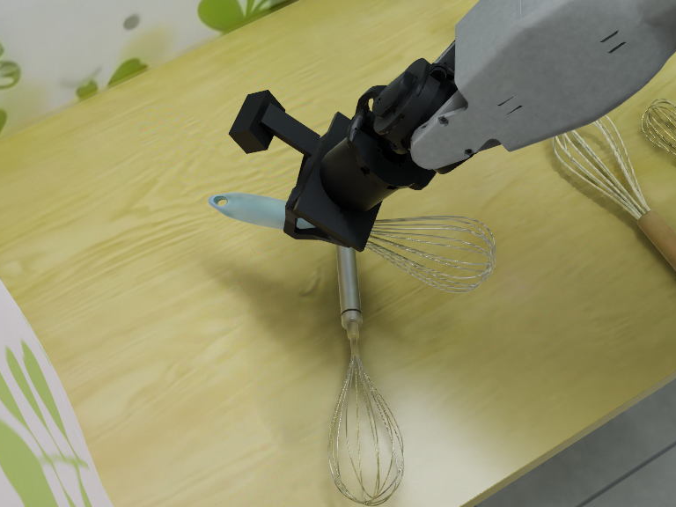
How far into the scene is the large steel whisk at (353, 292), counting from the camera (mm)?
I'd estimate 931 mm.
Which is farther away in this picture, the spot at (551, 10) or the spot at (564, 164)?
The more distant is the spot at (564, 164).
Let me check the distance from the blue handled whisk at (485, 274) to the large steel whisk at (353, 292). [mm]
The distance is about 152 mm.
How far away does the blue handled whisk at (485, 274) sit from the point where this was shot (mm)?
826 mm or so.
